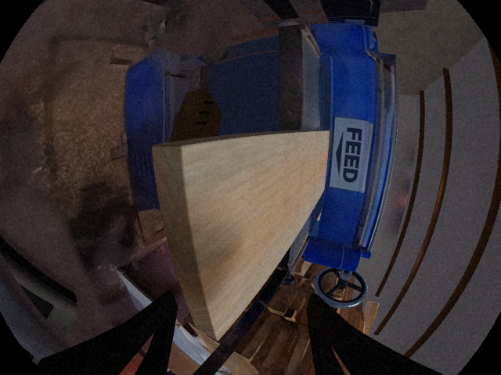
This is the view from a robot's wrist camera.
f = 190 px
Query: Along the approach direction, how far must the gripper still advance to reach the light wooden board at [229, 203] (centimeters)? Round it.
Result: 4 centimeters
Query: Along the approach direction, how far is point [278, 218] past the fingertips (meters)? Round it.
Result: 0.11 meters
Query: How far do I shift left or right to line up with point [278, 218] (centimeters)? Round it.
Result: 3 centimeters to the right
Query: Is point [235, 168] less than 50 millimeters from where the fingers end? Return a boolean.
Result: False
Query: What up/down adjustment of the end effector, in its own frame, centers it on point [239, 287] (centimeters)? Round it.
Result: 4 centimeters down
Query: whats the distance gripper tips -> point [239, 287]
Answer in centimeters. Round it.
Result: 6 centimeters
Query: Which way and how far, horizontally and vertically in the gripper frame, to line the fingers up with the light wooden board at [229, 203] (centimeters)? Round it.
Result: 1 centimeter to the left and 4 centimeters up
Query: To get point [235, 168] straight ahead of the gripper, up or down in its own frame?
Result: Up
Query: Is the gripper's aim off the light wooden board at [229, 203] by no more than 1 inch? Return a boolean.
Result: False
